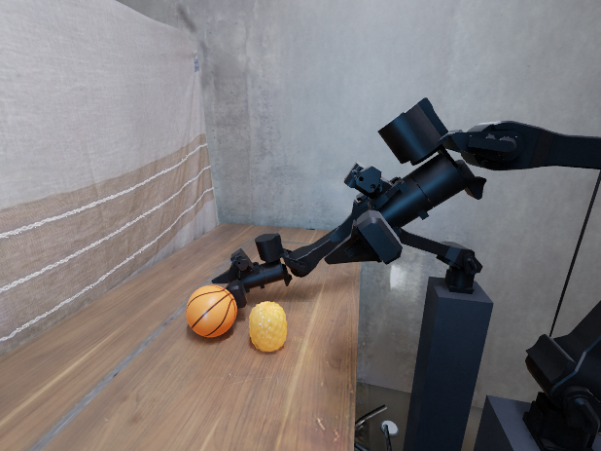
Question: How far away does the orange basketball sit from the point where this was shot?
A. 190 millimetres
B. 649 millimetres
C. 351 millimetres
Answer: B

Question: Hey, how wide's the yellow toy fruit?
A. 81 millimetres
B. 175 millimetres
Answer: A

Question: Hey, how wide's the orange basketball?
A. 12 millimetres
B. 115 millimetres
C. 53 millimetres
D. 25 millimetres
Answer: B

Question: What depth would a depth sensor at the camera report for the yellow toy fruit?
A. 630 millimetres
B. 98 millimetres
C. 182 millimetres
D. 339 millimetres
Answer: A

